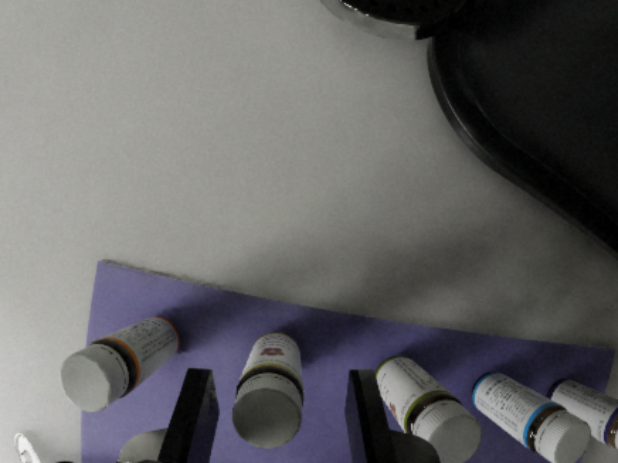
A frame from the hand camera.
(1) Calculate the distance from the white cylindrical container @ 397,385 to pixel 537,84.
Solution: 141 mm.
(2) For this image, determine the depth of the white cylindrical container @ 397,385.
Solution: 146 mm.
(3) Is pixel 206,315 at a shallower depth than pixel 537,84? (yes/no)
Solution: No.
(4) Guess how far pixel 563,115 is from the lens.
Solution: 134 mm.
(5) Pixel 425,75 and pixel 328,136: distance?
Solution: 70 mm.
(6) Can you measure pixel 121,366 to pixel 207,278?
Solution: 77 mm.
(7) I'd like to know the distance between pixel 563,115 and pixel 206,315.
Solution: 193 mm.
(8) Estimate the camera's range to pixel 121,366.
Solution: 111 mm.
